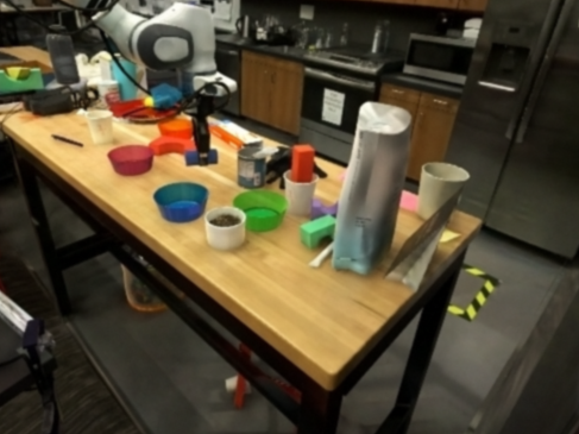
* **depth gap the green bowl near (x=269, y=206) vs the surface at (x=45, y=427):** 0.32 m
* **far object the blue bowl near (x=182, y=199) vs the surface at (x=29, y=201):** the surface at (x=29, y=201)
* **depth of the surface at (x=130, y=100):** 1.60 m
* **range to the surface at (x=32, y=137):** 1.22 m
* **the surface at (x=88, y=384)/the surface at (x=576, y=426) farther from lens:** the surface at (x=88, y=384)
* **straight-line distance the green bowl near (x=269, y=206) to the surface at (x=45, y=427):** 0.56 m
